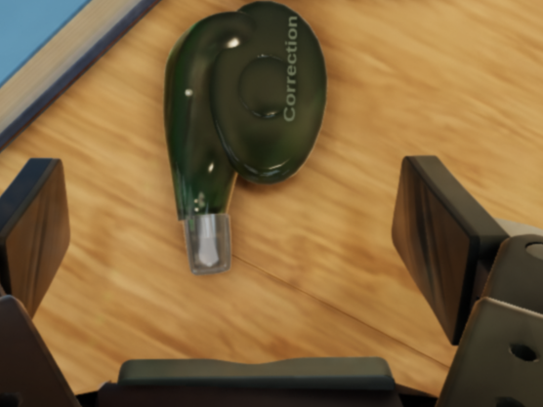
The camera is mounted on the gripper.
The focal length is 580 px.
Input: Does aligning the hand with the spot at pixel (514,58) involve moving right? Yes or no?
Output: yes
Input: What lateral offset separates the green correction tape near (235,104) from the gripper's fingertips?
Output: 0.2 cm to the right
Input: Along the tool's pointing axis, how far past the tip is the green correction tape near (235,104)?
Output: approximately 4.3 cm
Input: wrist camera: gripper needs up or down to point at the spot at pixel (514,58)?
Output: up
